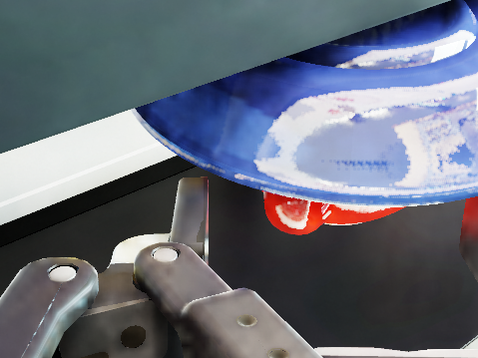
Question: Question for the scene: gripper goes 200 mm ahead in its facing direction — is pixel column 27, row 228 still beyond it? Write 1 for yes and 0 for no.
Answer: 1

Question: Question for the scene: gripper goes 500 mm ahead in its facing direction — is pixel column 378, row 228 still beyond it? Write 1 for yes and 0 for no.
Answer: 0

Question: Question for the scene: gripper goes 500 mm ahead in its facing direction — is pixel column 411, row 231 still beyond it? Write 1 for yes and 0 for no.
Answer: 0

